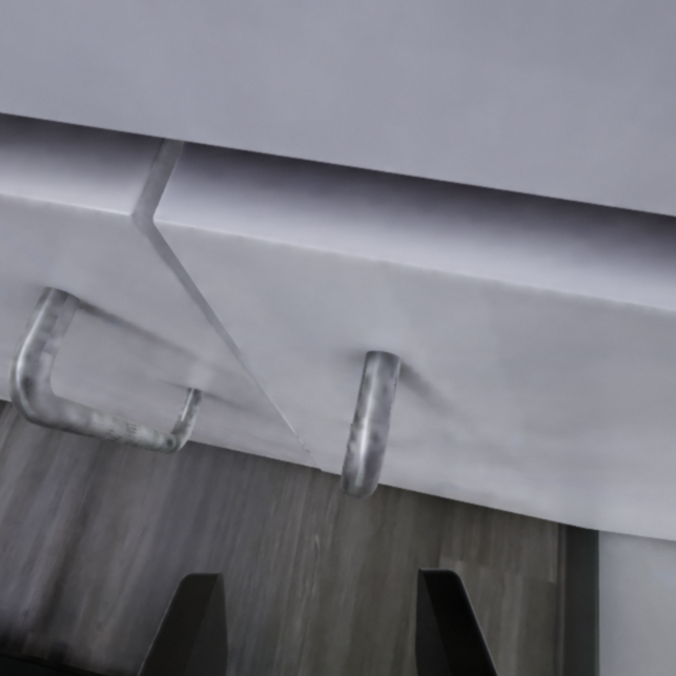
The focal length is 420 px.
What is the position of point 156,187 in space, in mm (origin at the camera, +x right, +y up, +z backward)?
(-28, 23, -64)

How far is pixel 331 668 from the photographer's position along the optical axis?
71.9cm

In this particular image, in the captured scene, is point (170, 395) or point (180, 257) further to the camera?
point (170, 395)

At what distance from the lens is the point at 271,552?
0.778 meters

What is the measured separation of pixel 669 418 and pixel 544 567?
2.758ft

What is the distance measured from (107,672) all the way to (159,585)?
14.8cm

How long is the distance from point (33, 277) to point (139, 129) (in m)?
0.066

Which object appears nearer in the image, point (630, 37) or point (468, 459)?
point (630, 37)

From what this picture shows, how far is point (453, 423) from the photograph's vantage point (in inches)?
5.66

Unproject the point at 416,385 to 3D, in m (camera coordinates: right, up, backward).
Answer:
(0.020, -0.012, -0.109)

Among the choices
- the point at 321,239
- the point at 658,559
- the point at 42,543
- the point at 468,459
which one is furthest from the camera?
the point at 42,543

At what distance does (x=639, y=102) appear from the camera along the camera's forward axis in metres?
0.032

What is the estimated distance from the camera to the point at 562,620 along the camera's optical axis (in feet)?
2.420

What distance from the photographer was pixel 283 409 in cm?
19.0

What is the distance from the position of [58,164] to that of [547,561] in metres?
0.934

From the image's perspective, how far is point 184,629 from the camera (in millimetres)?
59

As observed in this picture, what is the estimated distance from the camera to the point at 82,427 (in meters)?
0.111

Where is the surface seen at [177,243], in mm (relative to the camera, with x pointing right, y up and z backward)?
(-24, 14, -63)

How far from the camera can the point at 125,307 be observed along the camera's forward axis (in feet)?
0.325

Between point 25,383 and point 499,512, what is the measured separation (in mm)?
865

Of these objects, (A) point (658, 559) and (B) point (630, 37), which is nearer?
(B) point (630, 37)

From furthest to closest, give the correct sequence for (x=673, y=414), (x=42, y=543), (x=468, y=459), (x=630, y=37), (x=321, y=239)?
(x=42, y=543) > (x=468, y=459) > (x=673, y=414) > (x=321, y=239) > (x=630, y=37)

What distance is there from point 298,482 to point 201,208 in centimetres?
82.0
